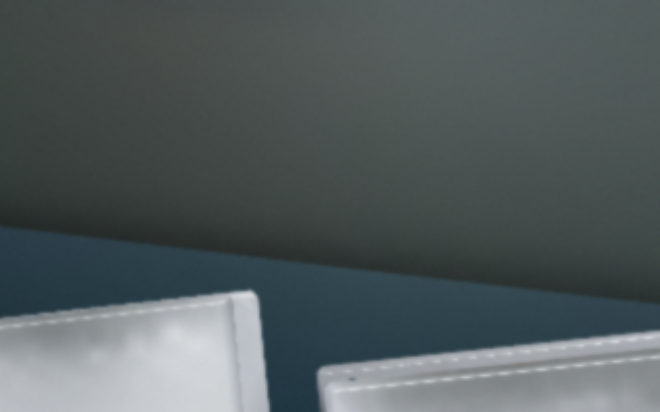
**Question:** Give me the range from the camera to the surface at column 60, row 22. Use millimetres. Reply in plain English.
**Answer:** From where the picture was taken, the surface at column 60, row 22 is about 341 mm away.

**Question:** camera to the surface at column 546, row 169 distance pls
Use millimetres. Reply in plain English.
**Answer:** The distance from the camera to the surface at column 546, row 169 is 329 mm.

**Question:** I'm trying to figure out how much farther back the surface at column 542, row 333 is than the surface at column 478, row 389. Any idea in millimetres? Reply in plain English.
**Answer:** The surface at column 542, row 333 sits deeper in the scene than the surface at column 478, row 389, by 157 mm.

